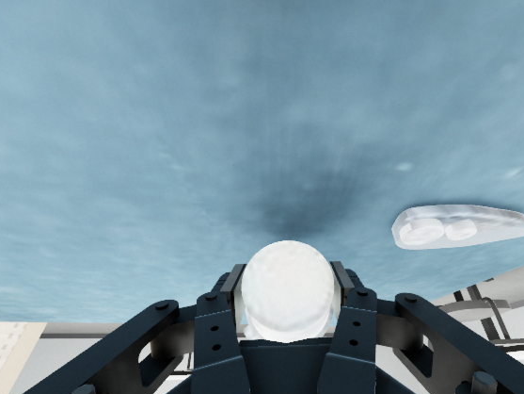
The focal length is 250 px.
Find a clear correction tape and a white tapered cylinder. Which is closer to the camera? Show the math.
Clear correction tape: pixel (468, 223), depth ≈ 14.2 cm
White tapered cylinder: pixel (273, 302), depth ≈ 12.2 cm
Comparison: 12.2 < 14.2
Closer to the camera: white tapered cylinder
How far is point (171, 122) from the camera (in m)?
0.097
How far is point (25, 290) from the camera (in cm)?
24.7
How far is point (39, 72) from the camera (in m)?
0.080
